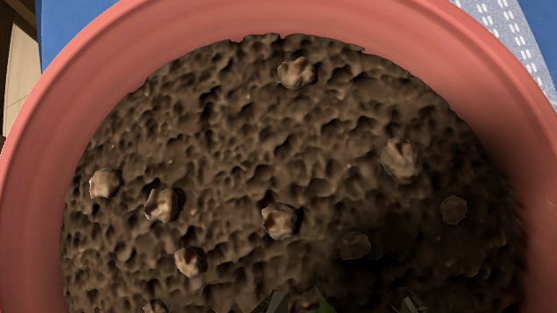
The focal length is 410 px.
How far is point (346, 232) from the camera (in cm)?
21.6
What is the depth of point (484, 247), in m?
0.21
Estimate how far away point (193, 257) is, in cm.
20.5
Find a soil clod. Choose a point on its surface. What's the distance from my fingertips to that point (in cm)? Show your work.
Where the fingertips would meet: at (342, 291), depth: about 13.9 cm
Soil clod: at (407, 166), depth: about 20.4 cm
Ahead = object depth - fingertip depth = 20.4 - 13.9 = 6.5 cm
Right of the fingertips: about 3.3 cm
Down from the fingertips: about -4.9 cm
Distance = sqrt(ahead^2 + right^2 + down^2) = sqrt(6.5^2 + 3.3^2 + (-4.9)^2) = 8.8 cm
